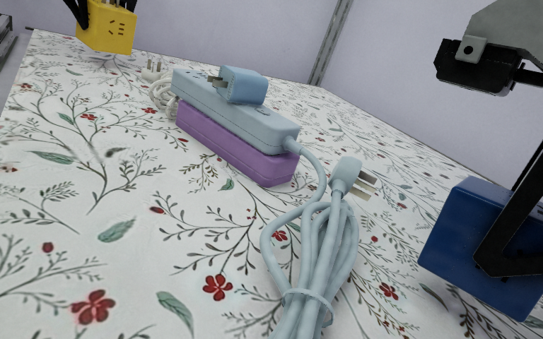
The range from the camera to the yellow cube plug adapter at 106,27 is 45.9 centimetres.
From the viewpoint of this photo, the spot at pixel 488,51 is 18.6 centimetres away.
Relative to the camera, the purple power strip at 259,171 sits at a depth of 30.6 centimetres.
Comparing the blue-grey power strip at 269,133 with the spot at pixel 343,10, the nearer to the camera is the blue-grey power strip at 269,133.
